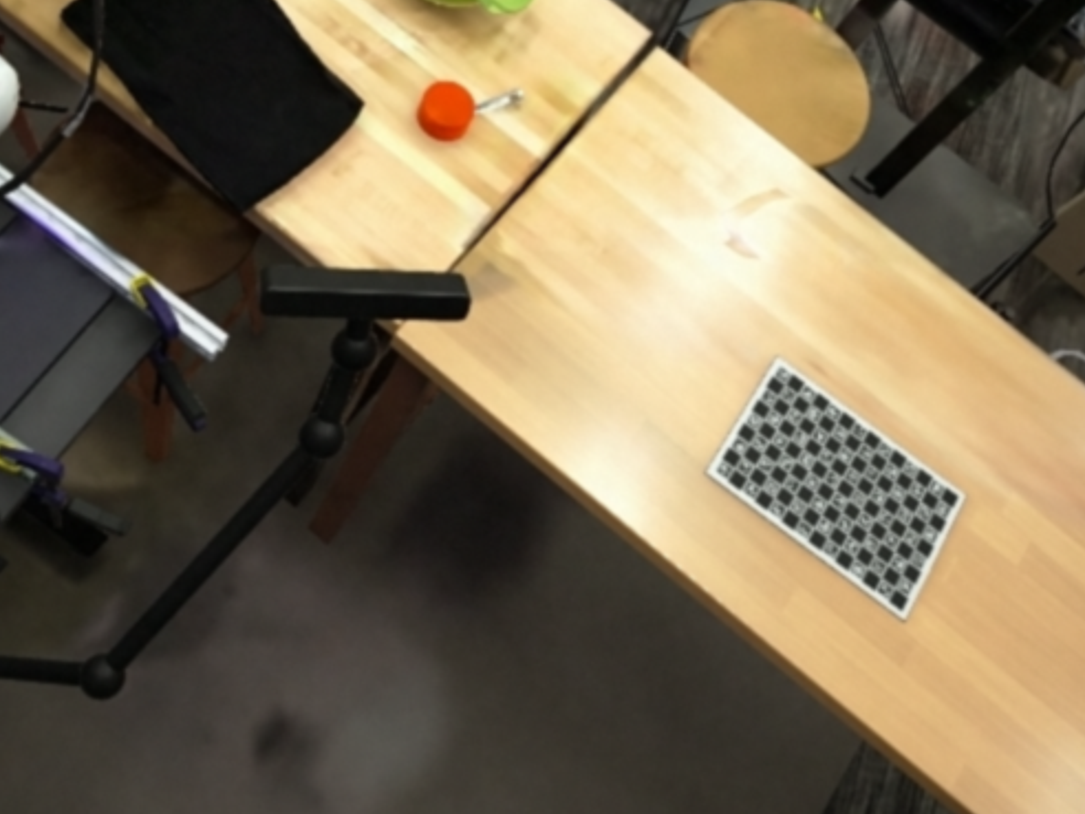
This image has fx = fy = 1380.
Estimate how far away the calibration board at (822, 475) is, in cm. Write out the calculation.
True size ≈ 29.8 cm
Edges: (740, 414), (934, 558)
Size in the image = √((934 − 740)² + (558 − 414)²) = 242 px
Depth = focal length × true size ÷ size in the image = 1380 × 29.8 ÷ 242 = 169.9 cm
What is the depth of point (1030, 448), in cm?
183.5
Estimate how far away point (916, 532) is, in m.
1.74
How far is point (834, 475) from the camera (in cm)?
174.0
